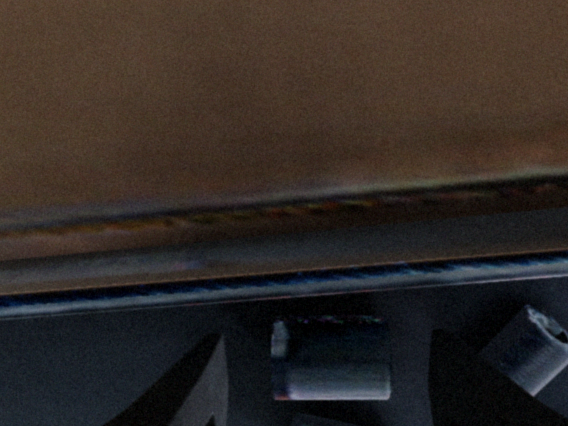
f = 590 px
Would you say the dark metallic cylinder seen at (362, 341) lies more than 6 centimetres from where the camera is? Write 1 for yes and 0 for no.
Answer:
1
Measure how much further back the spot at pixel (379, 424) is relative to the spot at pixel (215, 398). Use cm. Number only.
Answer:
3.3
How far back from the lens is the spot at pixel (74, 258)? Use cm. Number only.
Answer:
11.8
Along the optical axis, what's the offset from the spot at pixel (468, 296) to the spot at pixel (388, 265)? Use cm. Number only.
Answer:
-3.1
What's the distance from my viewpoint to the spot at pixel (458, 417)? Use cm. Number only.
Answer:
9.1
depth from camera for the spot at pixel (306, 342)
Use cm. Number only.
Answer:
11.0
